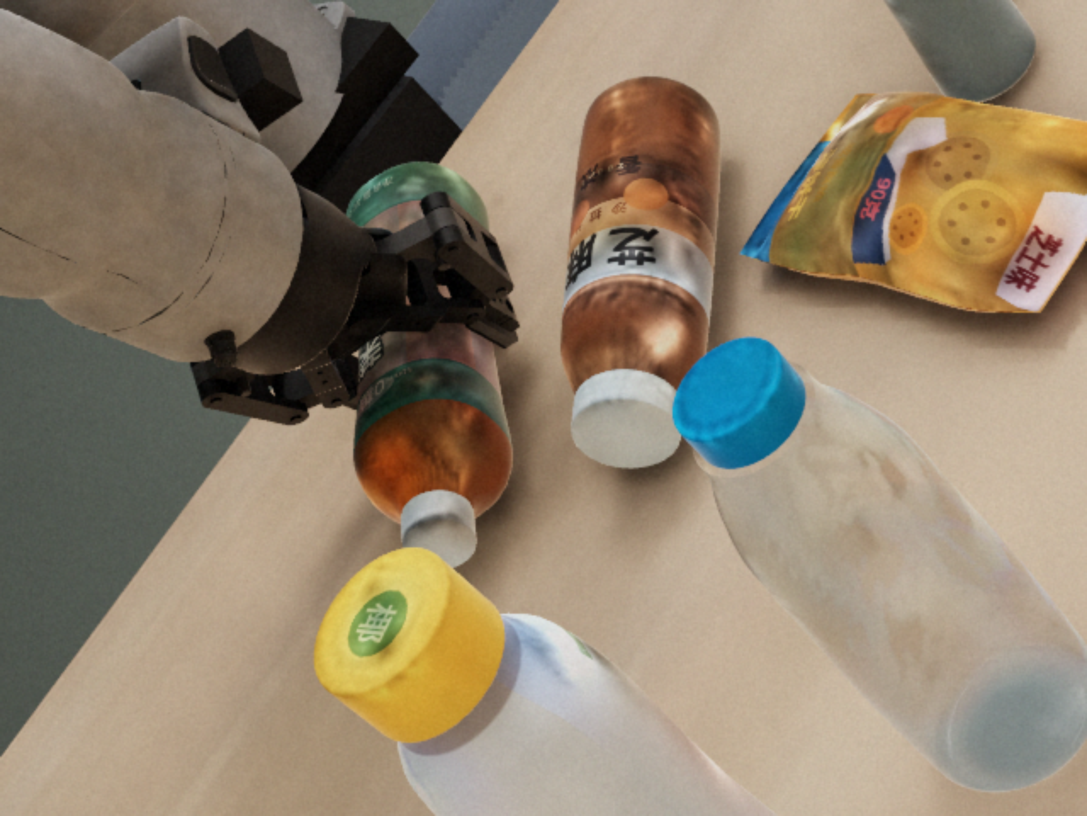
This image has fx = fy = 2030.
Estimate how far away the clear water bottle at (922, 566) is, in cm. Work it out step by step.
Real size ~ 5.8 cm
Edge pixels: (825, 655), (979, 515)
Size in the image = sqrt((979 - 825)**2 + (655 - 515)**2) = 208 px
Distance from the camera = focal length * real size / size in the image = 2030 * 5.8 / 208 = 56.6 cm
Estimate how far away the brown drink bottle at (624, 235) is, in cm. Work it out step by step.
Real size ~ 5.9 cm
Edge pixels: (570, 231), (714, 242)
Size in the image = sqrt((714 - 570)**2 + (242 - 231)**2) = 144 px
Distance from the camera = focal length * real size / size in the image = 2030 * 5.9 / 144 = 83.2 cm
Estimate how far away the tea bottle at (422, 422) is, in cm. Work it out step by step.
Real size ~ 6.2 cm
Edge pixels: (355, 427), (505, 417)
Size in the image = sqrt((505 - 355)**2 + (427 - 417)**2) = 150 px
Distance from the camera = focal length * real size / size in the image = 2030 * 6.2 / 150 = 83.9 cm
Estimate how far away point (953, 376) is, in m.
0.732
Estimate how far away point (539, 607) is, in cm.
79.4
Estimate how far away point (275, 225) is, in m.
0.728
